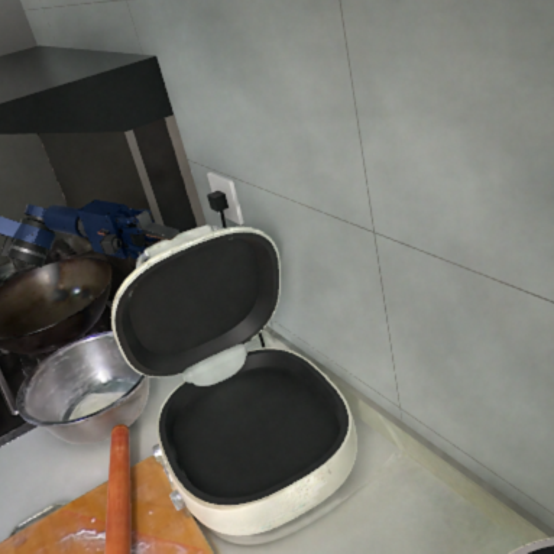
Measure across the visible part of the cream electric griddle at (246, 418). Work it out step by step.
Actual span ≈ 41.9 cm
Opposite edges: (177, 236), (286, 522)
Apparent span = sqrt((286 - 177)^2 + (522 - 236)^2) = 306 px
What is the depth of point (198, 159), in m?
1.106
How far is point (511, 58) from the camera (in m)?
0.479
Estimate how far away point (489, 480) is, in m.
0.766
